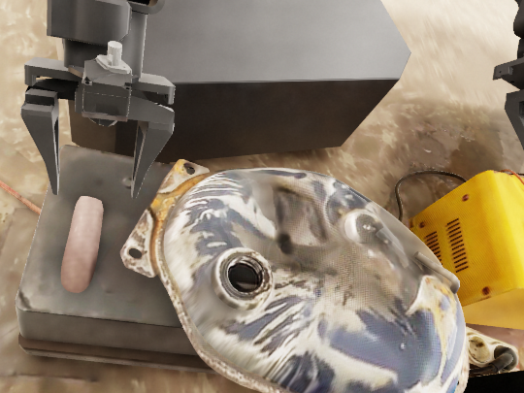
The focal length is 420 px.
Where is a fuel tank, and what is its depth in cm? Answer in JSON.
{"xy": [269, 250], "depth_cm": 45.7}
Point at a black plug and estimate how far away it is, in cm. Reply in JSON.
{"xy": [507, 362], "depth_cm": 74.0}
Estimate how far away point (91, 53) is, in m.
0.29
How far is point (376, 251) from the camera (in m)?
0.42
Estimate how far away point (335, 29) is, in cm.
73.9
